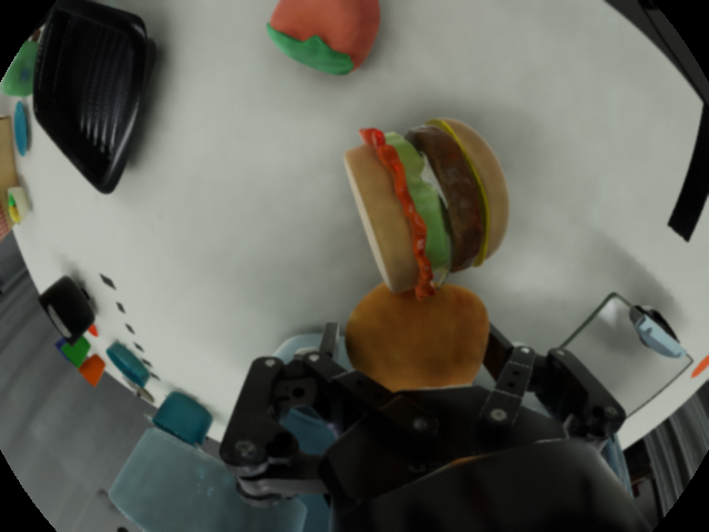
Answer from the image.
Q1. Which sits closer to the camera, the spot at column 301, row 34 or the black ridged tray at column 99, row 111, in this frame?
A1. The spot at column 301, row 34

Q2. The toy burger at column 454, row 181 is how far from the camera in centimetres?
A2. Approx. 8.6 cm

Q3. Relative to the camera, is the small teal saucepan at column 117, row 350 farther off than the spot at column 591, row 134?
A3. Yes

